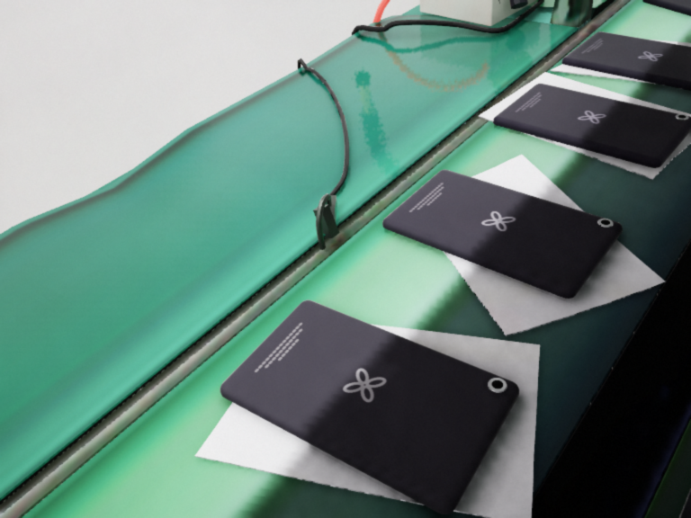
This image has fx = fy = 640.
The depth of the small tablet @ (646,67) exceeds that of the white sheet @ (528,308) by 31.6 cm.
Relative to the camera, the black cable @ (300,62) sits at a depth of 99.6 cm.
The straight-line distance between the small tablet @ (646,67) and the white sheet @ (528,308) is 50.4 cm.
The spot at pixel (518,305) and the spot at pixel (397,446) differ in depth, and the closer of them is the spot at pixel (397,446).
When the spot at pixel (618,161) and the spot at pixel (659,437) are compared by distance to the camera, the closer is the spot at pixel (659,437).
